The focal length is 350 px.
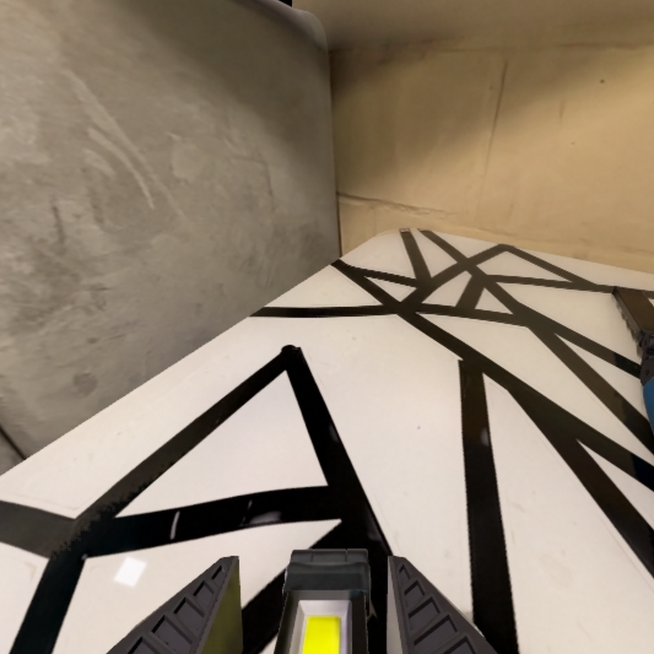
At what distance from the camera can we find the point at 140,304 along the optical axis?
1.187ft

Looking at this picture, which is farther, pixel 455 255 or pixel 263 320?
pixel 455 255

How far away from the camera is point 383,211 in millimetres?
549

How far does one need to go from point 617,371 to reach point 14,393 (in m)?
0.491

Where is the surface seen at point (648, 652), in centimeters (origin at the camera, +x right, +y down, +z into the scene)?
(12.9, 12.9, 13.7)

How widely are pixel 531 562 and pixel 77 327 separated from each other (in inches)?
14.80

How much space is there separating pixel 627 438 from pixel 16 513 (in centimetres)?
35.5

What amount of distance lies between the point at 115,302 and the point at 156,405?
0.144 metres

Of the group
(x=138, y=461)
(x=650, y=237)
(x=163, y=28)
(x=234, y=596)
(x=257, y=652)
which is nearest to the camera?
(x=234, y=596)

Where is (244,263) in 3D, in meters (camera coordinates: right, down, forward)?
(-0.103, -0.085, 0.451)

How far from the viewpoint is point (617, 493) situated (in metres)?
0.185

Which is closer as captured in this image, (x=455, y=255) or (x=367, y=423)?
(x=367, y=423)

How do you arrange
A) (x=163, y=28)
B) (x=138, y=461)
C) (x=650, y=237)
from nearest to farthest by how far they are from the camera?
(x=138, y=461) < (x=163, y=28) < (x=650, y=237)

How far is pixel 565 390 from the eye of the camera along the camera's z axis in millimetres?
244

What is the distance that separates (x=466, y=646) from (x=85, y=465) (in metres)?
0.227

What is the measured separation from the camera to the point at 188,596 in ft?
0.270

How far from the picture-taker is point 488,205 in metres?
0.451

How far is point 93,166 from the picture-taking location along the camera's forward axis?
0.973ft

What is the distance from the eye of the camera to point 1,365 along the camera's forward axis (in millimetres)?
299

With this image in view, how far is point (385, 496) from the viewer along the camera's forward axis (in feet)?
0.634

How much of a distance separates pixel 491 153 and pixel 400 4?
0.770ft

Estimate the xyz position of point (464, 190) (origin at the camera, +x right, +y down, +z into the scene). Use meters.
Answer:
(0.195, -0.193, 0.463)

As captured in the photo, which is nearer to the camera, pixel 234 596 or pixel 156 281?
pixel 234 596
